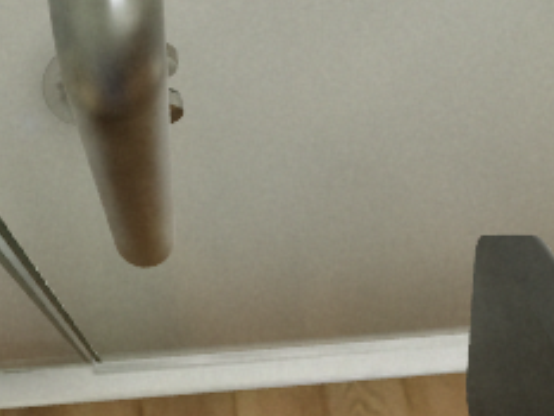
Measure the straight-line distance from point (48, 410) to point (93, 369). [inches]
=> 2.7 inches
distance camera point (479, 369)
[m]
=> 0.115 meters
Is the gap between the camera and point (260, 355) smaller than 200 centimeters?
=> yes
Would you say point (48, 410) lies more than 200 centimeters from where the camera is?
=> no
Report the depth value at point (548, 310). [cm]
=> 9.7 centimeters
